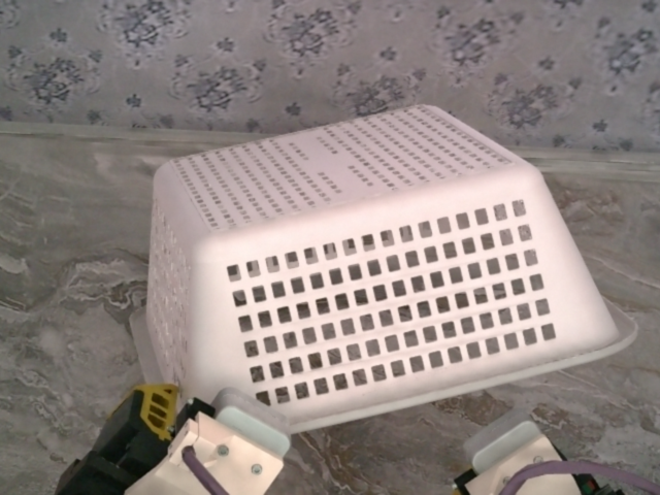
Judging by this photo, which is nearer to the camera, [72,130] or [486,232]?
[486,232]

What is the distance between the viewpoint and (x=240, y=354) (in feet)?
3.766

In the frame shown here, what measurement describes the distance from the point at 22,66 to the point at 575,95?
1.317 ft

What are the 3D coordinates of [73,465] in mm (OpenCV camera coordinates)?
(-132, 112, 1118)

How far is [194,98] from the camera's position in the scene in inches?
61.35

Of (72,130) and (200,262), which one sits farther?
(72,130)

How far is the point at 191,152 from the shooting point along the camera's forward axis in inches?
61.22

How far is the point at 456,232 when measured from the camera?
3.818 ft

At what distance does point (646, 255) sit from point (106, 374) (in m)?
0.407

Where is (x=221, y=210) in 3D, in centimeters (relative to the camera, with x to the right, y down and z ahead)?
(-6.1, -2.0, 121.6)

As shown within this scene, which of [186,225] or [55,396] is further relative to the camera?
[55,396]

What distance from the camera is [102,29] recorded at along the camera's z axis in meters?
1.493

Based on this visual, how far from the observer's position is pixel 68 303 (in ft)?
4.786

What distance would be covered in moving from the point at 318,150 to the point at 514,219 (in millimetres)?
209

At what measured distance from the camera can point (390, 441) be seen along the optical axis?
1435mm

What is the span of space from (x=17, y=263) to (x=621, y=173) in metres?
0.458

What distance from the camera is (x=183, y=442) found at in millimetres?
1050
